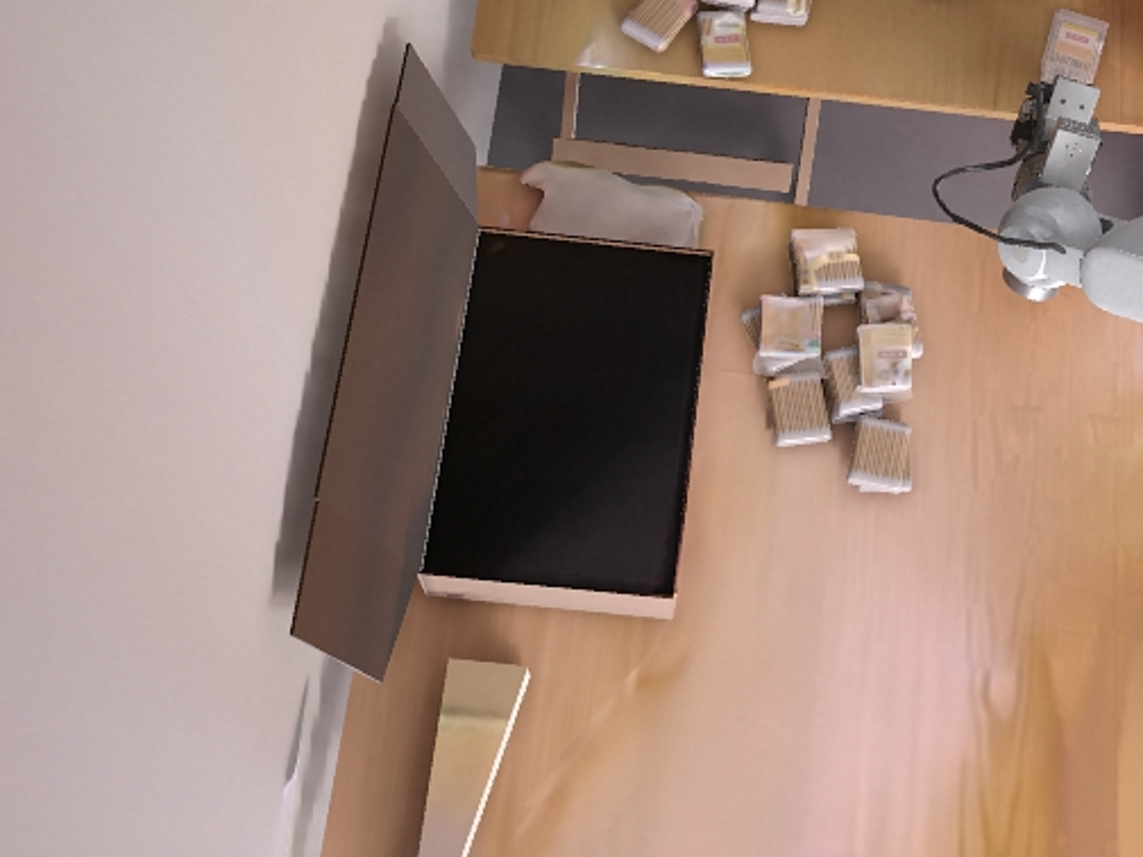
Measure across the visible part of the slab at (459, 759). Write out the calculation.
Actual span ~ 5.9 cm
Edges: (433, 755), (498, 765)
Span in pixels = sqrt((498 - 433)**2 + (765 - 755)**2) = 66 px
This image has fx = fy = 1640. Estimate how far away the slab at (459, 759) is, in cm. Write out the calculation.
Depth = focal length * actual span / span in pixels = 1640 * 5.9 / 66 = 146.6 cm
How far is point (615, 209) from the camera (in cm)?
170.5
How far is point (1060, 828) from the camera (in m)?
1.51
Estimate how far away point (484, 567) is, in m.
1.48
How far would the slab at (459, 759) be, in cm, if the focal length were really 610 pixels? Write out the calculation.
Depth = focal length * actual span / span in pixels = 610 * 5.9 / 66 = 54.5 cm
